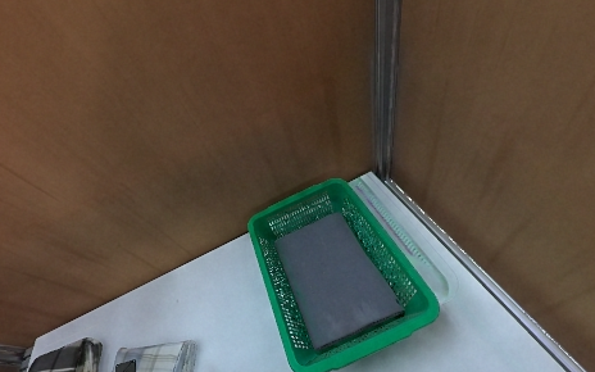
depth reading for the grey rectangular slab at (343, 304): 519 millimeters
range to the green plastic basket at (317, 363): 415 millimeters
nearer to lens (the surface at (46, 28) / the surface at (121, 162)): the surface at (46, 28)
less depth (the surface at (562, 253) vs the surface at (593, 118)): the surface at (593, 118)
sensor-to-surface at (444, 44) distance: 412 millimeters
the surface at (591, 234) depth from viewpoint: 361 millimeters
